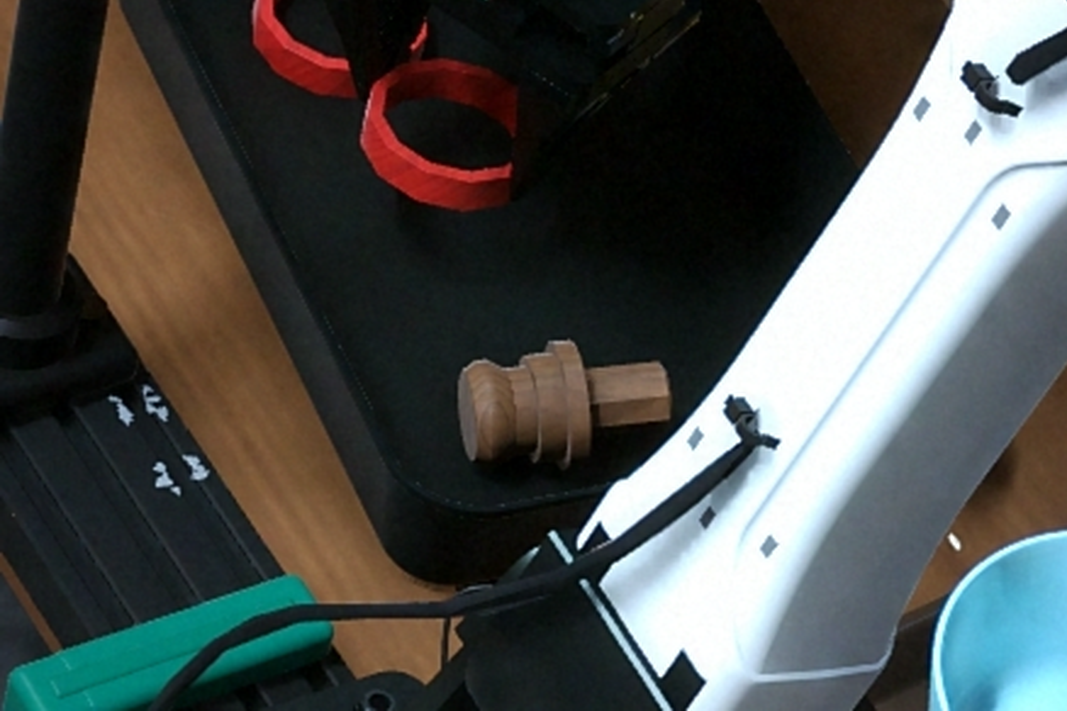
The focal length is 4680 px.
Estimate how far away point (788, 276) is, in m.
1.423
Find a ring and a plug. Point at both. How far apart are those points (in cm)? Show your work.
Ring: pixel (466, 183), depth ≈ 135.7 cm
Plug: pixel (559, 402), depth ≈ 132.5 cm
Difference in the image plane ≈ 6.9 cm
Depth difference = 135.7 - 132.5 = 3.2 cm
Distance = sqrt(difference in the image plane^2 + depth difference^2) = sqrt(6.9^2 + 3.2^2) = 7.6 cm
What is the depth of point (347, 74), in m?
1.425
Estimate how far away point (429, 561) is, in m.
1.300
